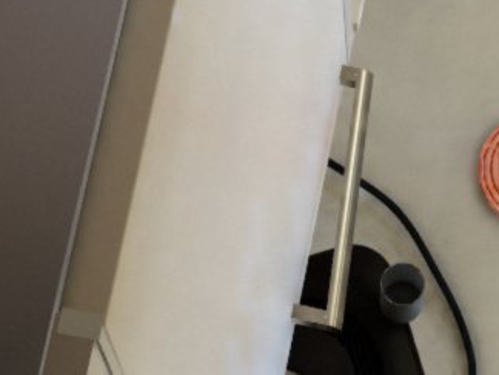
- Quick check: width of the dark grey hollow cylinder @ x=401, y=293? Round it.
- 3 cm.
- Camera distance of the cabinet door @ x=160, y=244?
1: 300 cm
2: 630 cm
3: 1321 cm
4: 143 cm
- 4
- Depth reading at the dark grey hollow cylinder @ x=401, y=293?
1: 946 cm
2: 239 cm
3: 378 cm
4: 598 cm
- 2
